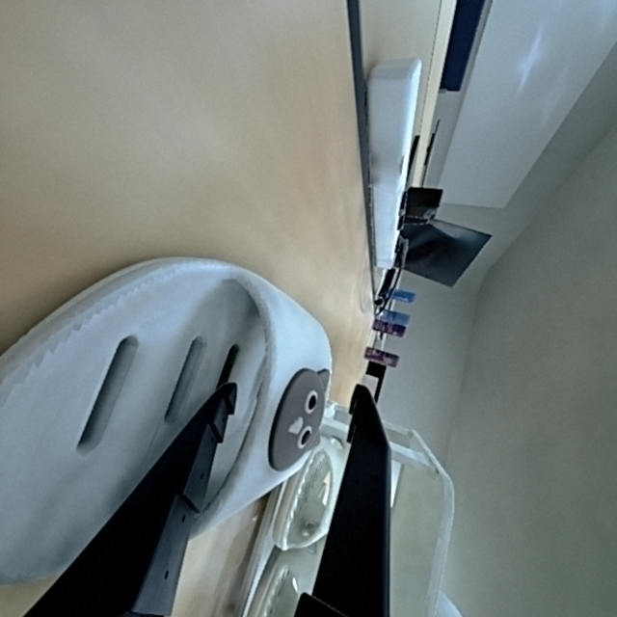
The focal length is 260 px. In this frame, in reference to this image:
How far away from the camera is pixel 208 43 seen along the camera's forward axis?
9.1 cm

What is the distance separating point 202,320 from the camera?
0.104 m

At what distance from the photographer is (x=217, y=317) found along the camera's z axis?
0.368ft

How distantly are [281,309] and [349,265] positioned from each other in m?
0.297

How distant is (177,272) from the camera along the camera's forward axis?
8.0cm

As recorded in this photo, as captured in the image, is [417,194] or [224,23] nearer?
[224,23]

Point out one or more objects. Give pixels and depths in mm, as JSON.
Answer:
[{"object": "power strip", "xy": [408, 208], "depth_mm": 394}]

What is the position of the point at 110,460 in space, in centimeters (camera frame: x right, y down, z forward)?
(-6.3, 4.8, 8.1)

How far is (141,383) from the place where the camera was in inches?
3.35

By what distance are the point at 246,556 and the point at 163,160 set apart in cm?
36.3

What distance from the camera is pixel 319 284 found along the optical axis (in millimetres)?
276

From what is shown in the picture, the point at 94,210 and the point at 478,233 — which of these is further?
the point at 478,233

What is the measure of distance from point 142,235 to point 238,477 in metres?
0.088

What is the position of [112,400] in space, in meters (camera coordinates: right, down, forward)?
(-0.061, 0.028, 0.079)

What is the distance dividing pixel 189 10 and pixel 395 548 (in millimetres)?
532

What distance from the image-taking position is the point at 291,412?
0.337 feet

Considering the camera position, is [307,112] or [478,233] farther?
[478,233]

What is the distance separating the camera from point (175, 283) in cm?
8.2
